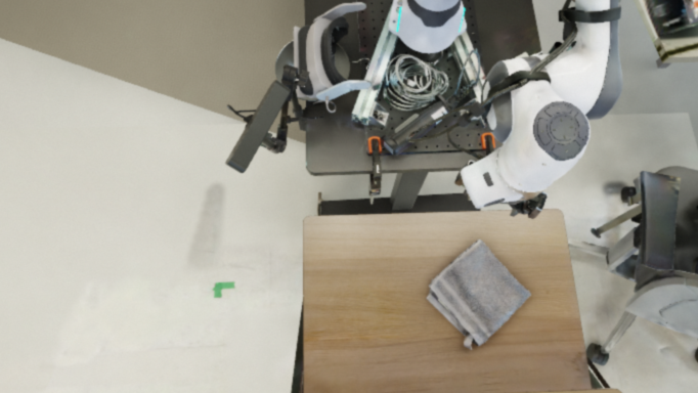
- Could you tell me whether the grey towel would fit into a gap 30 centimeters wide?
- Yes.
